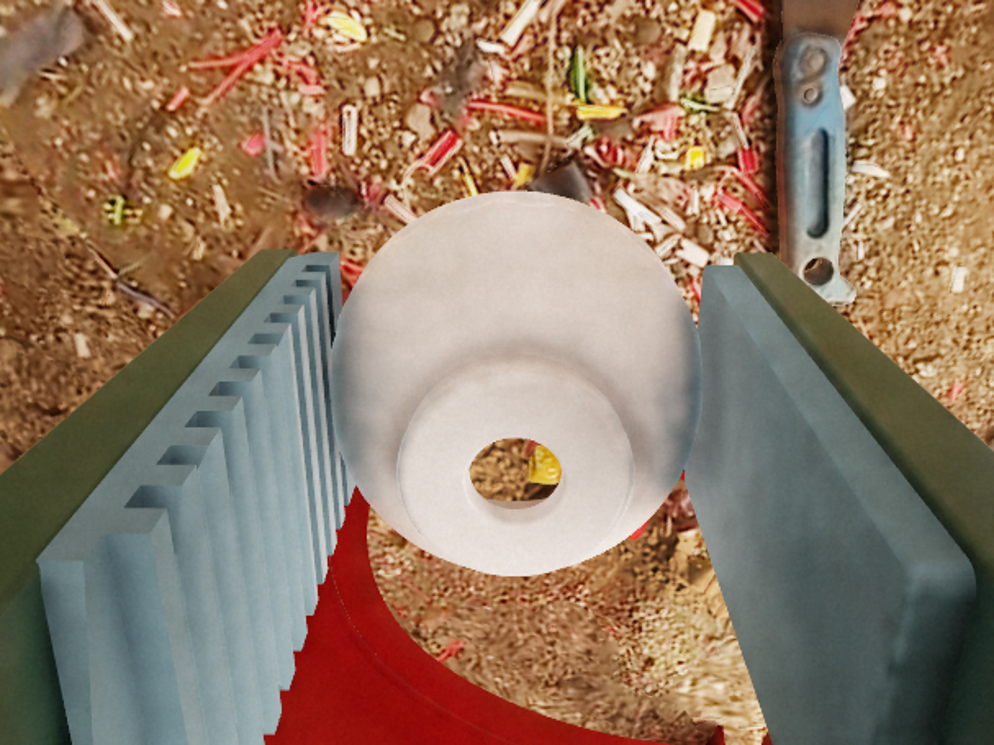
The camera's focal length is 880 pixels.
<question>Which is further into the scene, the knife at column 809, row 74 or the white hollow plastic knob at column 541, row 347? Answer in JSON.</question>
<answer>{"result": "knife"}</answer>
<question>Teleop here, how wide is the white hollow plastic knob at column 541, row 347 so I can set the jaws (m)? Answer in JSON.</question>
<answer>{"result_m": 0.031}</answer>
